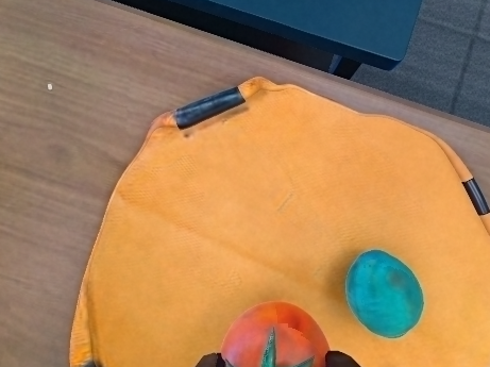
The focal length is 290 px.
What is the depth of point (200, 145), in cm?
21.7
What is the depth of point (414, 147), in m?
0.218
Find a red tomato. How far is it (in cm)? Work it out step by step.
Pixel: (259, 355)
Endpoints: (225, 361), (325, 361)
Span in the image = 325 − 225 = 100 px
Real span ≈ 4.8 cm
Distance from the camera = focal length × real span / span in the image = 290 × 4.8 / 100 = 13.9 cm
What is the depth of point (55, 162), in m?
0.220
